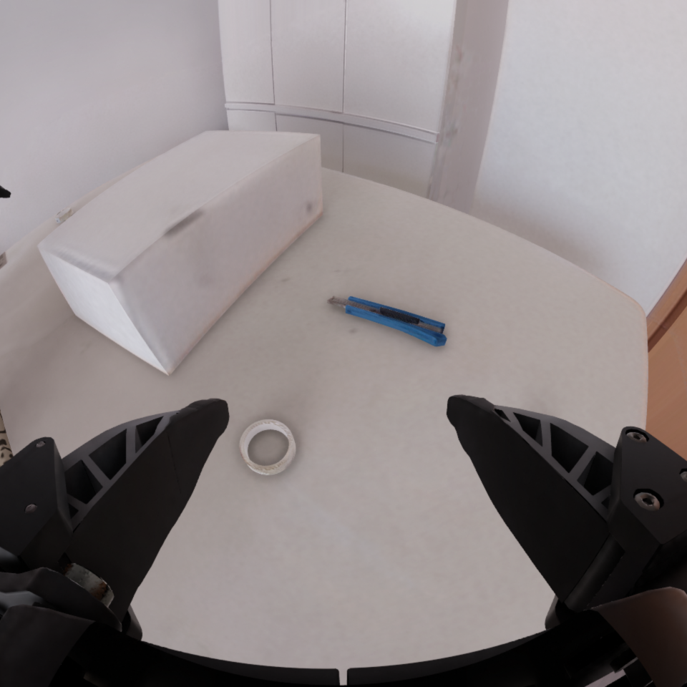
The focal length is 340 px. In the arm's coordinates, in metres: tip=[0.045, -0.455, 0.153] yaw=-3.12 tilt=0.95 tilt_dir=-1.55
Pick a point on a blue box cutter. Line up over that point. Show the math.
Blue box cutter: pixel (416, 326)
Spot straight below the gripper: (338, 507)
Error right in the image ≈ 0.084 m
Error up in the image ≈ 0.170 m
Image right, in the arm's axes = (cos(yaw), sin(yaw)) = (cos(-3.12), sin(-3.12)) = (-1.000, -0.022)
Image up, in the arm's axes = (-sin(yaw), cos(yaw)) = (0.022, -1.000)
Move = error right × image right + error up × image up = 0.084 × (-1.000, -0.022) + 0.170 × (0.022, -1.000) = (-0.080, -0.172) m
New position = tip + move = (0.045, -0.455) + (-0.080, -0.172) = (-0.035, -0.627) m
Length of the move = √((-0.080)² + (-0.172)²) = 0.190 m
Lined up before moving (within 0.02 m)? 0.190 ≥ 0.02, so no
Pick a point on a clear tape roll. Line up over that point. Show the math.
Clear tape roll: pixel (290, 456)
Spot straight below the gripper: (338, 507)
Error right in the image ≈ -0.036 m
Error up in the image ≈ 0.039 m
Image right, in the arm's axes = (cos(yaw), sin(yaw)) = (cos(-3.12), sin(-3.12)) = (-1.000, -0.022)
Image up, in the arm's axes = (-sin(yaw), cos(yaw)) = (0.022, -1.000)
Move = error right × image right + error up × image up = -0.036 × (-1.000, -0.022) + 0.039 × (0.022, -1.000) = (0.037, -0.038) m
New position = tip + move = (0.045, -0.455) + (0.037, -0.038) = (0.082, -0.493) m
Length of the move = √(0.037² + (-0.038)²) = 0.053 m
Lined up before moving (within 0.02 m)? 0.053 ≥ 0.02, so no
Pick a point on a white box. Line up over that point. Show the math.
White box: pixel (185, 204)
Spot straight below the gripper: (338, 507)
Error right in the image ≈ -0.139 m
Error up in the image ≈ 0.233 m
Image right, in the arm's axes = (cos(yaw), sin(yaw)) = (cos(-3.12), sin(-3.12)) = (-1.000, -0.022)
Image up, in the arm's axes = (-sin(yaw), cos(yaw)) = (0.022, -1.000)
Move = error right × image right + error up × image up = -0.139 × (-1.000, -0.022) + 0.233 × (0.022, -1.000) = (0.144, -0.230) m
New position = tip + move = (0.045, -0.455) + (0.144, -0.230) = (0.189, -0.685) m
Length of the move = √(0.144² + (-0.230)²) = 0.271 m
Lined up before moving (within 0.02 m)? 0.271 ≥ 0.02, so no
